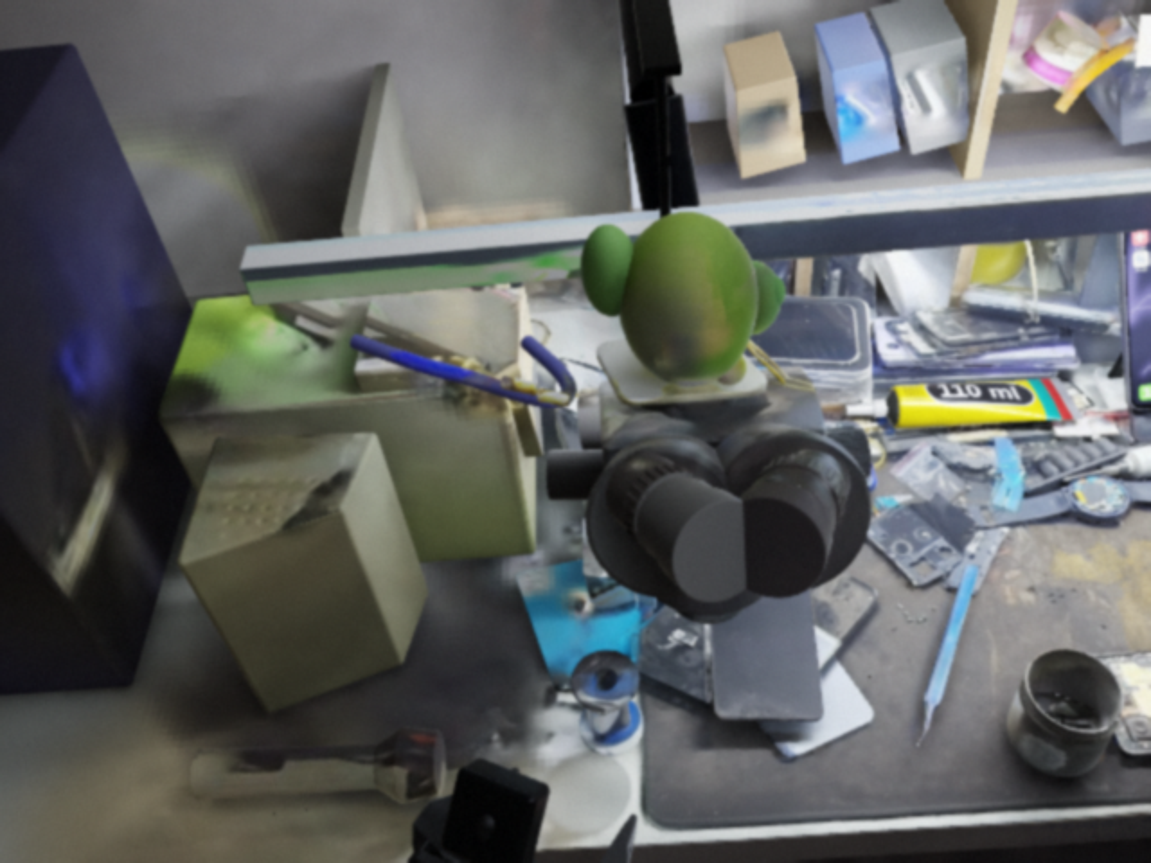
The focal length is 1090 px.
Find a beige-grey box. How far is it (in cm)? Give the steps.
Location: (347, 561)
Endpoints: (194, 591), (405, 521)
Size in pixels = √((405 - 194)² + (591 - 521)²) = 222 px
Real size ≈ 15.0 cm
Distance = focal length · real size / size in pixels = 1090 · 15.0 / 222 = 73.6 cm
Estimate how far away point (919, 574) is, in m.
0.79
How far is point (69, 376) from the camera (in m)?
0.73
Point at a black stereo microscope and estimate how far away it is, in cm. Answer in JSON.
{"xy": [750, 522], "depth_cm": 41.7}
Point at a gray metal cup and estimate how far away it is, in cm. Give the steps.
Location: (1090, 687)
Endpoints: (1036, 769), (1092, 656)
Size in pixels = √((1092 - 1036)² + (769 - 656)²) = 126 px
Real size ≈ 7.9 cm
Distance = focal length · real size / size in pixels = 1090 · 7.9 / 126 = 68.3 cm
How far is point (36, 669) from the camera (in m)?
0.77
